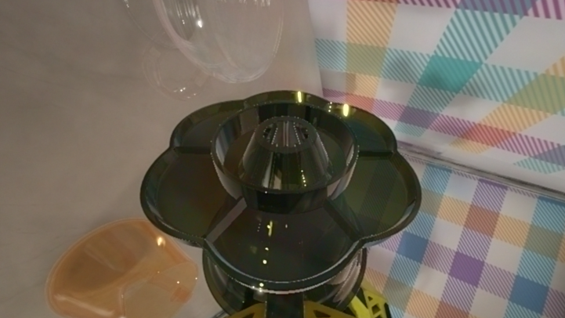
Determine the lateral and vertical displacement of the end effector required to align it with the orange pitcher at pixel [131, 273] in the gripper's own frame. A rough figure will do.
Left by 0.13 m, down by 0.04 m

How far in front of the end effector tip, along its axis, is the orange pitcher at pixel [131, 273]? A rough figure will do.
Roughly 0.08 m

